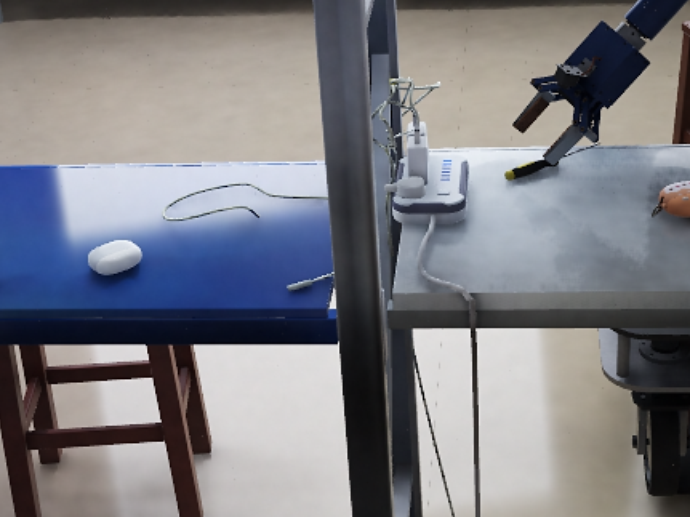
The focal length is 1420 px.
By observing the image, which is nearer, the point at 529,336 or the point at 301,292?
the point at 301,292

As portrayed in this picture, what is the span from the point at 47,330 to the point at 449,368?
1.207 meters

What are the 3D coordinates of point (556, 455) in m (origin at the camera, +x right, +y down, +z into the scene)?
(0.376, 0.350, 2.511)

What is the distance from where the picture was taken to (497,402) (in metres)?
2.664

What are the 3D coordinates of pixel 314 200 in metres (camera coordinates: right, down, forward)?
(-0.041, -0.077, 1.905)

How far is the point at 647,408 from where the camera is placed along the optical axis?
2282mm

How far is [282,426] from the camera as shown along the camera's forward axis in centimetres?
264.6

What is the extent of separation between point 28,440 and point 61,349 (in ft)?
2.014

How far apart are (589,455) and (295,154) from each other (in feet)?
4.776

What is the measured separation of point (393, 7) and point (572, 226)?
0.381 metres

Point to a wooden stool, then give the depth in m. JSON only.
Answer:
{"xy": [181, 360], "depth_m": 2.479}

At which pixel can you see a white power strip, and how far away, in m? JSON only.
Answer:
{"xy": [441, 199], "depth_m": 1.786}

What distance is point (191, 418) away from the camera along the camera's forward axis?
8.347 feet

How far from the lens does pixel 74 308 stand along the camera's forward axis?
170.0cm

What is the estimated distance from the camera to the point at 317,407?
8.832 feet

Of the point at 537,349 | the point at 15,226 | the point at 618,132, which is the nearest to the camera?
the point at 15,226

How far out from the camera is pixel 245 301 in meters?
1.685

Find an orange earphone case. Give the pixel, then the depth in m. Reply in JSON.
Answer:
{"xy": [682, 204], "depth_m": 1.743}

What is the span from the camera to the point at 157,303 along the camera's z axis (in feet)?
5.565

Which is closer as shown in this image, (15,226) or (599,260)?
(599,260)
